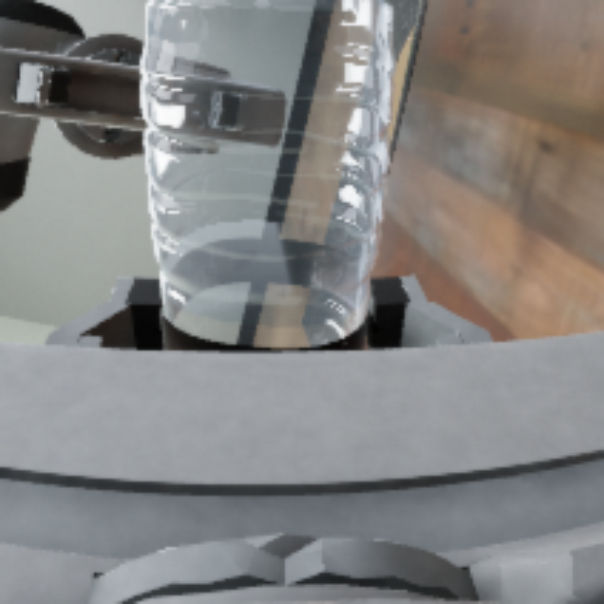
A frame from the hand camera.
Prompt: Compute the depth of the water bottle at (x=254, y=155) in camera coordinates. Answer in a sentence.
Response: The distance between the lens and the water bottle at (x=254, y=155) is 116 millimeters.

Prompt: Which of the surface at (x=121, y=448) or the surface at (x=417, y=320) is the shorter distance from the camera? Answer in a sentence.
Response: Between the surface at (x=417, y=320) and the surface at (x=121, y=448), the nearer to the camera turns out to be the surface at (x=121, y=448).

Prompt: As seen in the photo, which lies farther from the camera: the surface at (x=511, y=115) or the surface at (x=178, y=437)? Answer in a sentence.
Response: Between the surface at (x=511, y=115) and the surface at (x=178, y=437), the one lying at greater depth is the surface at (x=511, y=115).

